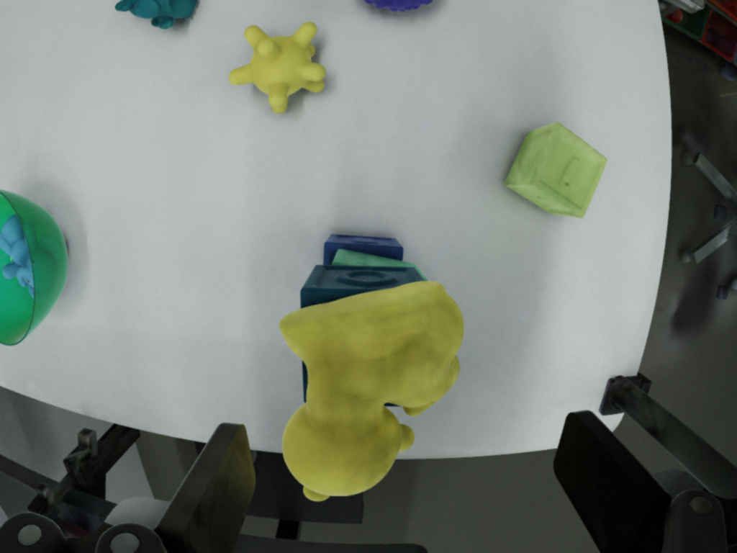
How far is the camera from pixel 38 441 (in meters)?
0.67

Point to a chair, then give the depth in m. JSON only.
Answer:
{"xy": [717, 180], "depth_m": 0.898}

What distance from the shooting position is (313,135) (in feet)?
0.92

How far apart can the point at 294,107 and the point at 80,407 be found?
42.1 centimetres

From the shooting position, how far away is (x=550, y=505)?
1.31 meters

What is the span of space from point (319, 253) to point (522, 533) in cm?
180.5

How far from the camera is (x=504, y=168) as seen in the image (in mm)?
288

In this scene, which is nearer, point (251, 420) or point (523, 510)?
point (251, 420)

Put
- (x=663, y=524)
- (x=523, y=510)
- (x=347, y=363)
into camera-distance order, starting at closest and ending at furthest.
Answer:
1. (x=663, y=524)
2. (x=347, y=363)
3. (x=523, y=510)

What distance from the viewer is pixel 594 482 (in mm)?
64

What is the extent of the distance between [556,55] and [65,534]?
69.3 cm

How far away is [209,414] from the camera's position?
33.4 cm

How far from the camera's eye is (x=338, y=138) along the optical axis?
0.923 ft

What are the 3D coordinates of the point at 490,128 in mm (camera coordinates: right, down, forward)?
(102, -124, 281)

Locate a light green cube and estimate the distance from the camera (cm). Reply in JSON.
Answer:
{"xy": [554, 155], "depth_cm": 23.5}

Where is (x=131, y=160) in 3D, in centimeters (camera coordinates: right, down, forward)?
(-21.8, -10.7, 27.8)

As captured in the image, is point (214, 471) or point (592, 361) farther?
point (592, 361)

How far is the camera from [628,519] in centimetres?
4.9

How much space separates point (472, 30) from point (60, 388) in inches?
23.30

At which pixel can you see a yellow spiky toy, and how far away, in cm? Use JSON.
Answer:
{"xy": [272, 72], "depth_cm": 22.3}
